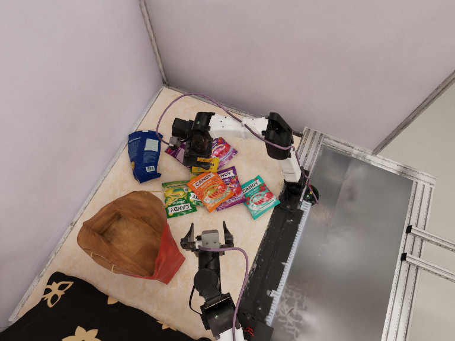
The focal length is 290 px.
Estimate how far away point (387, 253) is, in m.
1.117
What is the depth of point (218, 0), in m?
0.950
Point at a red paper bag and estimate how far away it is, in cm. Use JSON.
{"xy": [141, 250], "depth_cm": 111.6}
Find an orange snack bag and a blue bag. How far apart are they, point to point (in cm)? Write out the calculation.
Orange snack bag: pixel (211, 183), depth ≈ 117.0 cm
Blue bag: pixel (142, 157), depth ≈ 120.0 cm
Difference across the image ≈ 30.7 cm
Depth difference = 120.0 − 117.0 = 3.0 cm
Straight-line distance = √(difference across the image² + depth difference²) = √(30.7² + 3.0²) = 30.8 cm
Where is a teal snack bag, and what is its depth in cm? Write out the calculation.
Location: (264, 198)
Edges: (247, 181), (267, 210)
Apparent span = √((267 − 247)² + (210 − 181)²) = 35 px
Physical span ≈ 15.1 cm
Distance = focal length × physical span ÷ apparent span = 290 × 15.1 ÷ 35 = 125.1 cm
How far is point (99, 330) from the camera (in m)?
0.877
